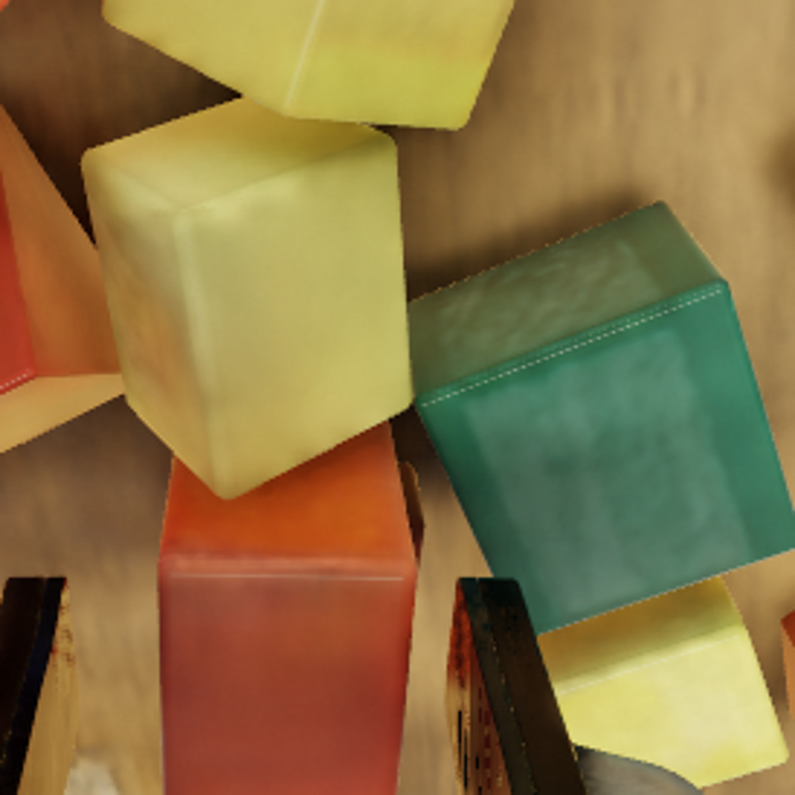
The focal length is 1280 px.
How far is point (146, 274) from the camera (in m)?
0.137
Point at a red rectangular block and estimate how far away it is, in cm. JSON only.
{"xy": [253, 677], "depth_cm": 13.7}
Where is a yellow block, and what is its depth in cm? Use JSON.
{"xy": [259, 245], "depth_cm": 13.0}
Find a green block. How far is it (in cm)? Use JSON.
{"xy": [581, 468], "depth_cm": 15.4}
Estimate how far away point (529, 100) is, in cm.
16.0
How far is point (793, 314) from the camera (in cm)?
17.4
